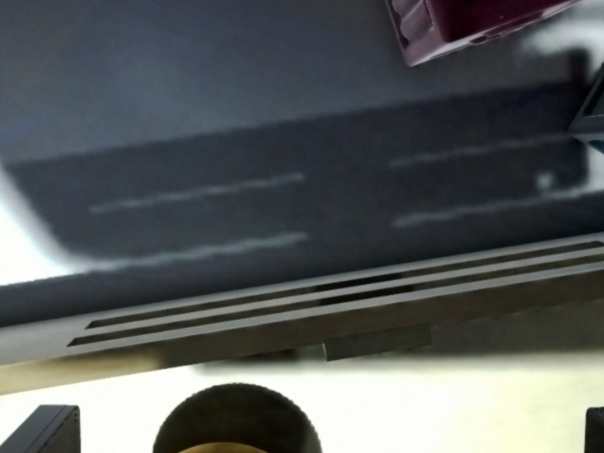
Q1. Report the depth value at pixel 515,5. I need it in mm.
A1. 182 mm

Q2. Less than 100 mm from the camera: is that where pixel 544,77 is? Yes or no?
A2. no

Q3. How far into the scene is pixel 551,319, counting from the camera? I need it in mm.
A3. 241 mm

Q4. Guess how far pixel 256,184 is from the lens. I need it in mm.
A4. 237 mm

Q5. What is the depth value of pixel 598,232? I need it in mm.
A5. 245 mm

